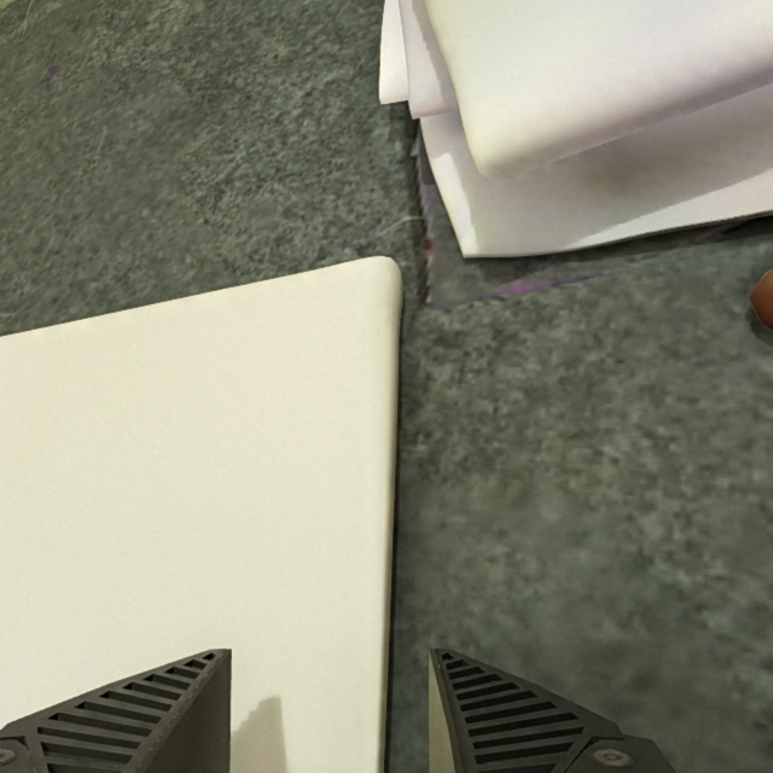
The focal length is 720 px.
- L/R offset from the fingertips to the surface at x=641, y=220: 0.080 m to the right.
- the surface at x=573, y=128/the surface at x=447, y=97 closer to jaws: The surface at x=573, y=128.
- the surface at x=641, y=220 depth: 0.193 m.
- fingers-to-surface at x=641, y=220 vertical offset, tool frame: 0.114 m up.
